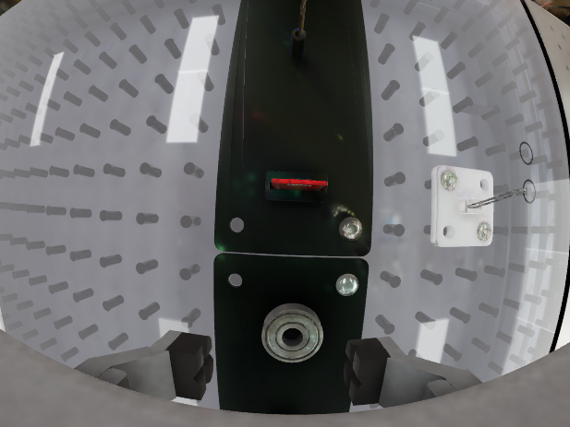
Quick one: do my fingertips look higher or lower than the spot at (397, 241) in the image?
lower
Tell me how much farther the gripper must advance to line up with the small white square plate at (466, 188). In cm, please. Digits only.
2.9
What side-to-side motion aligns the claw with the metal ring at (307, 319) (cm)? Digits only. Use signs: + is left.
-1.1
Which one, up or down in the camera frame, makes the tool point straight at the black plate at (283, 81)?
up
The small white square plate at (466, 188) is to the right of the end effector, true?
yes
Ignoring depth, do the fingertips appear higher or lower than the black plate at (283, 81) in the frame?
lower
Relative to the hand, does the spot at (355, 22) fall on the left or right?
right
